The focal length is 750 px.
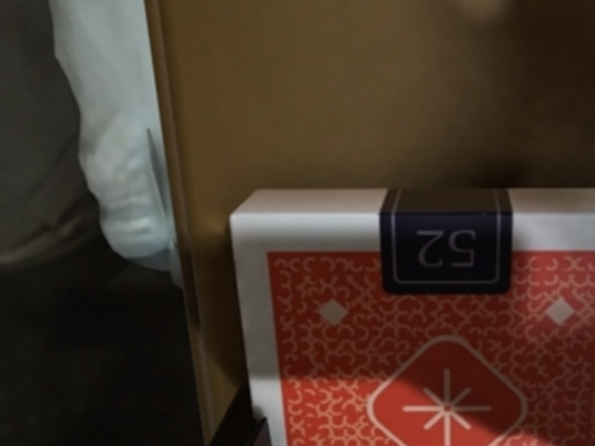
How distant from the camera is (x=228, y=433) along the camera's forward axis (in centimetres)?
12.4

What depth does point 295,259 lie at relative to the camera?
11.7 cm

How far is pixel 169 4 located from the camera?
14.4 cm

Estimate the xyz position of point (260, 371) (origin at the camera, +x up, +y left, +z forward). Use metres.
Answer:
(-0.024, 0.006, 0.124)

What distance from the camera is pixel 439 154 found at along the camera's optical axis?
0.14 metres

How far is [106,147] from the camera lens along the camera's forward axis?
2.619ft

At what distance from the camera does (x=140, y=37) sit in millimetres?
758

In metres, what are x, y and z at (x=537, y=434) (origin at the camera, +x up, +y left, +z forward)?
(-0.035, -0.040, 0.118)

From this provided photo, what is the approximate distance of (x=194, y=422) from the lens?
2.128 feet

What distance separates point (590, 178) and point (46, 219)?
775 mm

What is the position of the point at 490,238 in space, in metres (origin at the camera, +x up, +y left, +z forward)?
(-0.002, -0.029, 0.110)

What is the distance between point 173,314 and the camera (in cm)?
87.2

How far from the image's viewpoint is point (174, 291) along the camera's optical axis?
36.22 inches
